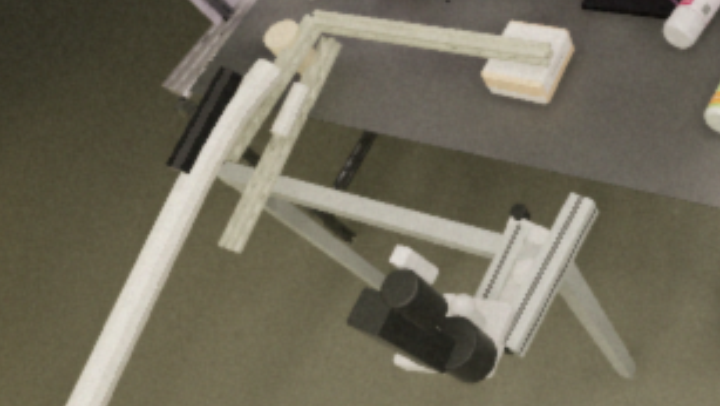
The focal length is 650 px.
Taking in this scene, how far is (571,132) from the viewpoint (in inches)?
40.62

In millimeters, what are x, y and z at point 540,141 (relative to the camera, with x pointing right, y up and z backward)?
(295, 103, -1053)

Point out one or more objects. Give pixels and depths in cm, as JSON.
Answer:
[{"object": "tissue box", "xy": [507, 71], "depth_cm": 107.8}]

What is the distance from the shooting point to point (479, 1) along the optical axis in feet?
4.18

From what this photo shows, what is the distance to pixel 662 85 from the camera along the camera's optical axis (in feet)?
3.23

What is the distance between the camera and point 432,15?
4.323 ft

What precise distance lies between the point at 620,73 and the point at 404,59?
1.436 feet

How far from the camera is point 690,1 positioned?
3.147ft

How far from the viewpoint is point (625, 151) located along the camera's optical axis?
3.169ft

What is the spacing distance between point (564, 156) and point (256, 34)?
2.637 feet

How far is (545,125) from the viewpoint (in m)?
1.06

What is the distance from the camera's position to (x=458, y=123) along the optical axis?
115.7 cm

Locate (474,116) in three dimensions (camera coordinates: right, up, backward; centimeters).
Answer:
(20.0, 15.6, -114.6)
